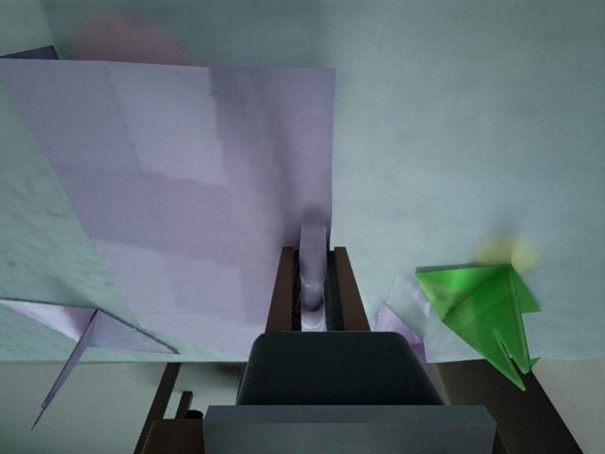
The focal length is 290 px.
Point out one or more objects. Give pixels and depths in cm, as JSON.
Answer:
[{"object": "lilac paper square", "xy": [175, 238], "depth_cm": 12.6}]

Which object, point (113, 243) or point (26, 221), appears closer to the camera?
point (113, 243)

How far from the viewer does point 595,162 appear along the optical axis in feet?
0.520

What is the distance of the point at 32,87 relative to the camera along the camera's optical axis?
0.099m

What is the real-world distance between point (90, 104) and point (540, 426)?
30.66 inches

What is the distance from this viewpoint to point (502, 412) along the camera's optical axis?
21.47 inches

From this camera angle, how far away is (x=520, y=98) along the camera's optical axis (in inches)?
5.46

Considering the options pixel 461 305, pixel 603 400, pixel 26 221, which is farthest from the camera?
pixel 603 400

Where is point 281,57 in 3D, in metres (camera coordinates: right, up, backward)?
(-0.009, 0.074, -0.129)

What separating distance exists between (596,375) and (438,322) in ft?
0.988

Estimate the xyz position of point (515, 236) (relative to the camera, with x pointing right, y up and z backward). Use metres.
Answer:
(0.137, -0.006, -0.189)

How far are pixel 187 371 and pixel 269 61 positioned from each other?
1428mm

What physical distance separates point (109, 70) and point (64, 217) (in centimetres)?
12.9

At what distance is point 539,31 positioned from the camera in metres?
0.123

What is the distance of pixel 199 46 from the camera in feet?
0.415

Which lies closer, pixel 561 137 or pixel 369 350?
pixel 369 350

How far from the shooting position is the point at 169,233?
0.412ft

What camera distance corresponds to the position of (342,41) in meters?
0.125
